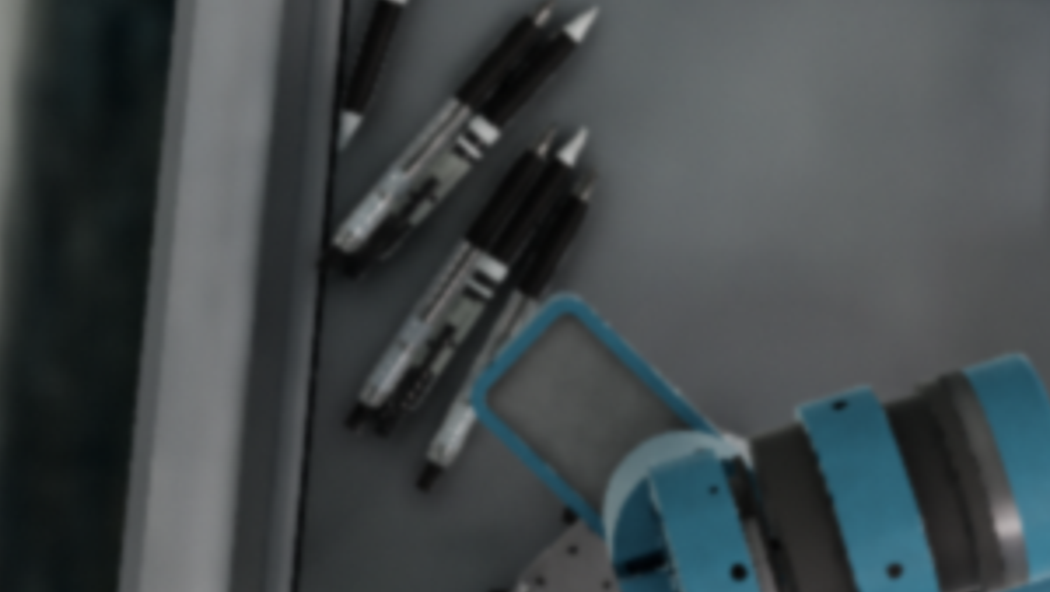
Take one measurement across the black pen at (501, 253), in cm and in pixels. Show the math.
True size ≈ 14.2 cm
Edges: (379, 437), (584, 129)
Size in the image = √((584 - 379)² + (437 - 129)²) = 370 px
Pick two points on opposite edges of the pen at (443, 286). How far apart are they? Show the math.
True size ≈ 14.1 cm
Edges: (349, 426), (556, 123)
Size in the image = √((556 - 349)² + (426 - 123)²) = 367 px
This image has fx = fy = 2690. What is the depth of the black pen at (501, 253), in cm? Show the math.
Distance = focal length × true size / size in the image = 2690 × 14.2 / 370 = 103.2 cm
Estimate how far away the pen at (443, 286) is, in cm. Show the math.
Distance = focal length × true size / size in the image = 2690 × 14.1 / 367 = 103.3 cm
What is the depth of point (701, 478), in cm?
66.1
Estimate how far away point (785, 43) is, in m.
1.074
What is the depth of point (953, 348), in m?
1.068
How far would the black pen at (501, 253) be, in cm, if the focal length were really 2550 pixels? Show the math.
Distance = focal length × true size / size in the image = 2550 × 14.2 / 370 = 97.9 cm
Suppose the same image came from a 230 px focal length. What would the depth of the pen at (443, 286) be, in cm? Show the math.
Distance = focal length × true size / size in the image = 230 × 14.1 / 367 = 8.8 cm
